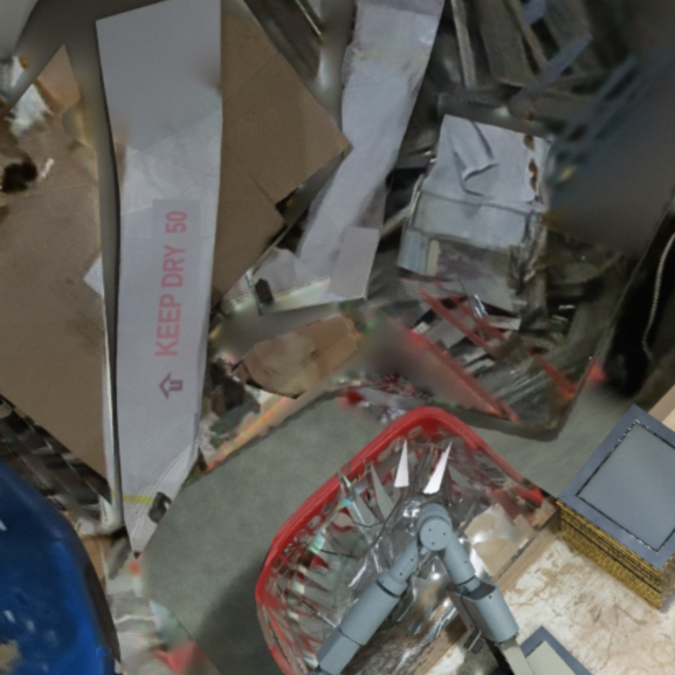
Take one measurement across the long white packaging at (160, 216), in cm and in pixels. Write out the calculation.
Physical size ≈ 112.3 cm
Opposite edges: (158, 2), (164, 514)
Apparent size = √((164 - 158)² + (514 - 2)²) = 512 px
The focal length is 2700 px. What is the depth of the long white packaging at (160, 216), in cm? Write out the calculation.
Depth = focal length · physical size / apparent size = 2700 · 112.3 / 512 = 592.2 cm
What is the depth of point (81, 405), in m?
5.52
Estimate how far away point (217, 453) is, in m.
5.49
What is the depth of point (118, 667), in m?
5.09
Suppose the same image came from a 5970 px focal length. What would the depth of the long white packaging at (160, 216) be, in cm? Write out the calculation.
Depth = focal length · physical size / apparent size = 5970 · 112.3 / 512 = 1309.4 cm
